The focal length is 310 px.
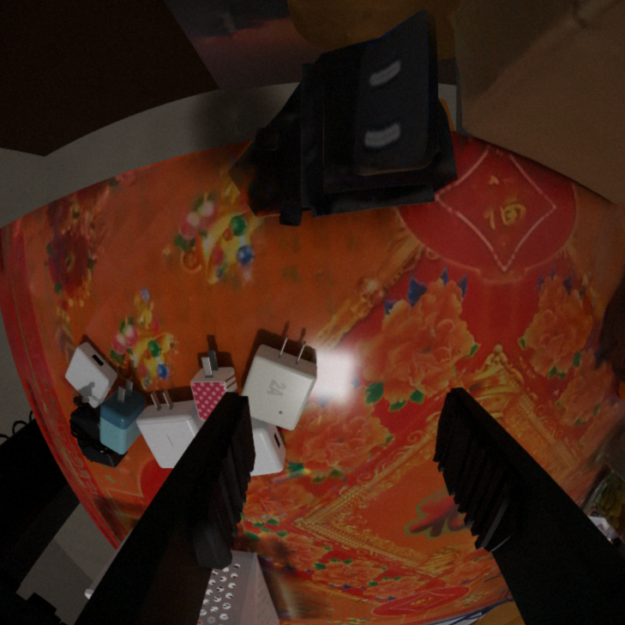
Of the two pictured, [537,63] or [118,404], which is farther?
[118,404]

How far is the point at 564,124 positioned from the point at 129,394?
0.364m

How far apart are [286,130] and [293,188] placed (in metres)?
0.036

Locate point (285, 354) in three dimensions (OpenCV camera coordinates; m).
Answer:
(-0.020, 0.030, 0.216)

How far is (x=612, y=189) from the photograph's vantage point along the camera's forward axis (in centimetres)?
15.2

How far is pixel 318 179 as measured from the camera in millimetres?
149

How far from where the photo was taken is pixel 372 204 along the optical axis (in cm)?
15.9

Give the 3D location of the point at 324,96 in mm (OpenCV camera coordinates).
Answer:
(6, -125, 146)

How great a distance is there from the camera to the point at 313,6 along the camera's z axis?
0.210 m

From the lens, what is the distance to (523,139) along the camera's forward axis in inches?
5.88

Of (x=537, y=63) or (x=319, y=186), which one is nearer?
(x=537, y=63)

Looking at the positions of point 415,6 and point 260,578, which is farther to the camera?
point 260,578

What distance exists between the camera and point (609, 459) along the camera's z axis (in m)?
0.240

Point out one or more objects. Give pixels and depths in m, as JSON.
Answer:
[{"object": "light blue charger", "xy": [117, 435], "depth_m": 0.201}, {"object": "white charger", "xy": [95, 379], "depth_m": 0.215}]

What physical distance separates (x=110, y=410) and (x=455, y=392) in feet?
0.783

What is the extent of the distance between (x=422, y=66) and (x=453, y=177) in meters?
0.098

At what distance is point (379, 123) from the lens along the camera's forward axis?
0.121m

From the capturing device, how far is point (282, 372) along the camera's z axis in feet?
0.653
